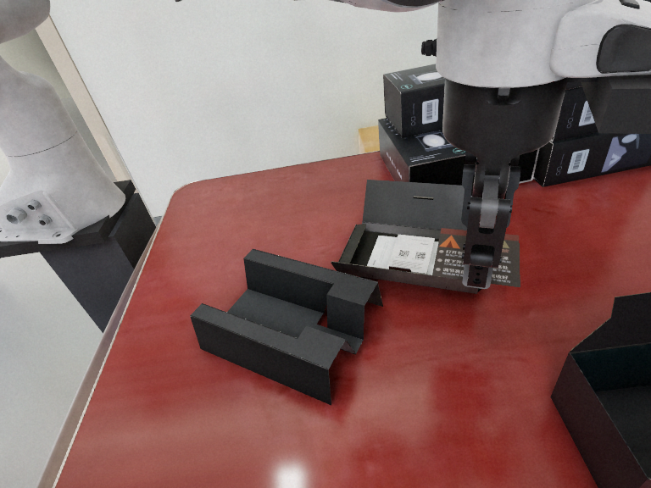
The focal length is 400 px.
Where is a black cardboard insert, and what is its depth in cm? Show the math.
Pixel: (267, 310)
Opposite edges: (259, 374), (307, 263)
Apparent size = sqrt((307 - 259)^2 + (374 - 263)^2) = 121 px
Physical size: about 13.7 cm
Depth = focal length * physical size / apparent size = 400 * 13.7 / 121 = 45.3 cm
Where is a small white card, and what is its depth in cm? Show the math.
Pixel: (404, 254)
Opposite edges: (393, 250), (430, 256)
Apparent size = sqrt((430 - 393)^2 + (256 - 250)^2) = 37 px
Physical size: about 4.9 cm
Depth = focal length * physical size / apparent size = 400 * 4.9 / 37 = 53.0 cm
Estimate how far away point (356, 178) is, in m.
0.724
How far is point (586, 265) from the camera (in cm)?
49.3
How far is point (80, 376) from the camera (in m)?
1.466
